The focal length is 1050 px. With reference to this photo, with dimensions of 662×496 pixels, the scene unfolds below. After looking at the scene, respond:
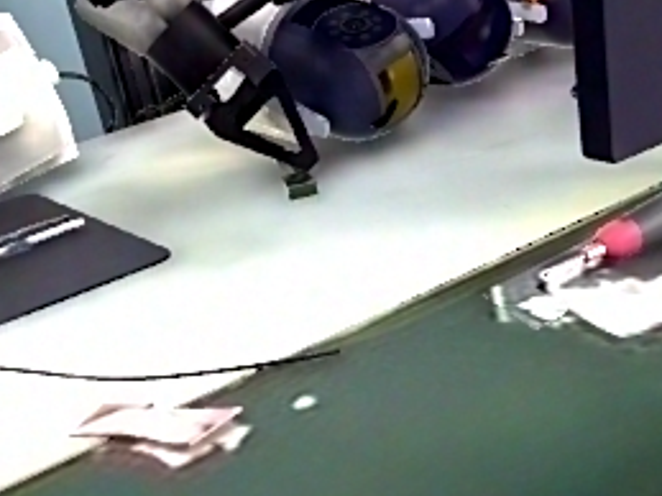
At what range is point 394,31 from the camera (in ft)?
2.76

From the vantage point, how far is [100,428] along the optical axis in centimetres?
48.3

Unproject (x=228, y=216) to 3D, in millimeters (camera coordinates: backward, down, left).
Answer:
(-766, -22, 74)

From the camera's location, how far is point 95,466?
1.506 feet

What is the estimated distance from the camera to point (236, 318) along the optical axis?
1.915ft

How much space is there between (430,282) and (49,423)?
21.5 centimetres

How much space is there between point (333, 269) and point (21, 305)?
0.20m

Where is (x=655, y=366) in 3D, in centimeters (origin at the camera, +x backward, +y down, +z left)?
(-44.7, 5.1, -14.0)

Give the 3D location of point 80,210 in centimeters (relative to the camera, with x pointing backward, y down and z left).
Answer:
(-85.5, -2.8, 20.1)

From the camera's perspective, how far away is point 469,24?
0.93 meters

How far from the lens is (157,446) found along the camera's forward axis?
1.528 feet

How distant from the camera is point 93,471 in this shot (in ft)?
1.49

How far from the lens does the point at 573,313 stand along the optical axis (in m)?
0.51

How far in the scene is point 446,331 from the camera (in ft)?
1.71
